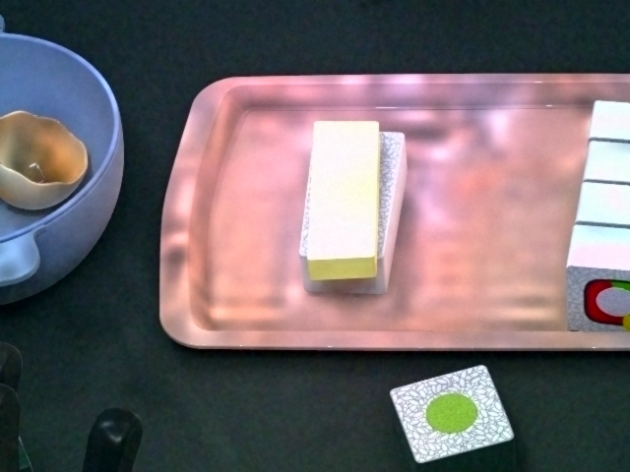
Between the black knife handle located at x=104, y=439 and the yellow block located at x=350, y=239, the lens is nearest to the black knife handle.
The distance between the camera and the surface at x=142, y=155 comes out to 105.2 centimeters.
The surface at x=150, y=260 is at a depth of 101.0 centimeters.
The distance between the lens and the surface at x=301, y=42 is 109.3 centimeters.
